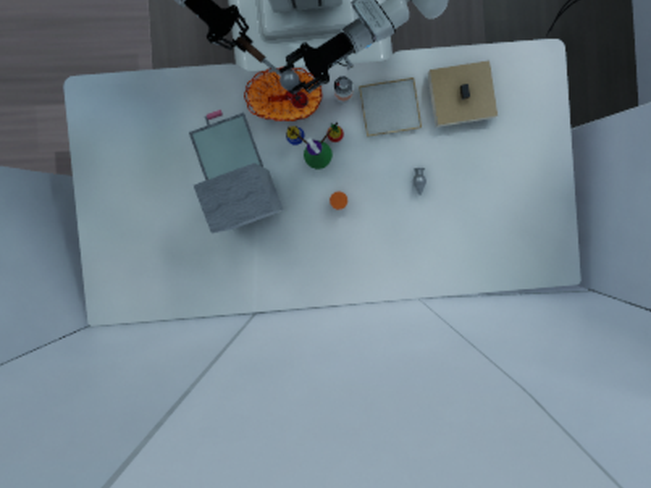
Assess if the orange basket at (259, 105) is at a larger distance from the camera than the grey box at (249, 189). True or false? true
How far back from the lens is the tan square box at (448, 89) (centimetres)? 132 cm
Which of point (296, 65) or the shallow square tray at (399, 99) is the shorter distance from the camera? the shallow square tray at (399, 99)
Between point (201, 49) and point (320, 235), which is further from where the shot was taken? point (201, 49)
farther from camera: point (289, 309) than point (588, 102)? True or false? false
